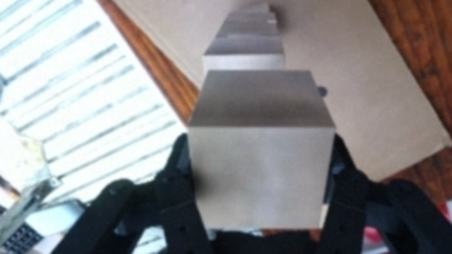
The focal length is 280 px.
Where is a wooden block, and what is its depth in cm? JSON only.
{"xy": [285, 153], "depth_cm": 11.6}
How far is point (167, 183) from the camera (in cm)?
11.0
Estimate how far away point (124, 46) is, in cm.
45.1
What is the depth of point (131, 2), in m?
0.41
